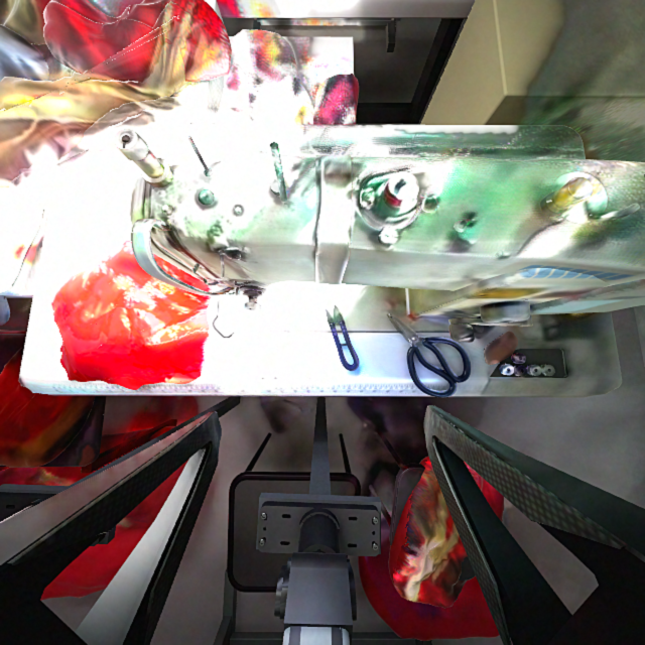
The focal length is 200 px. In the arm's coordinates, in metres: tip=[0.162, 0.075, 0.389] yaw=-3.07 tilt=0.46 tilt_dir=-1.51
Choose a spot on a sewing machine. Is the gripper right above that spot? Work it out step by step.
Sewing machine: pixel (492, 236)
Where the gripper would land: (321, 364)
Gap right in the picture: about 0.142 m
Gap up in the picture: about 0.118 m
Picture right, in the arm's axes = (cos(yaw), sin(yaw)) = (cos(-3.07), sin(-3.07)) = (-0.997, -0.072)
Picture up, in the arm's axes = (-sin(yaw), cos(yaw)) = (0.072, -0.997)
Move = gap right * picture right + gap up * picture up = 0.142 * (-0.997, -0.072) + 0.118 * (0.072, -0.997) = (-0.133, -0.128) m
New position = tip + move = (0.162, 0.075) + (-0.133, -0.128) = (0.029, -0.053) m
Distance to move = sqrt((-0.133)^2 + (-0.128)^2) = 0.185 m
Lined up (within 0.02 m)? 0.185 >= 0.02, so no
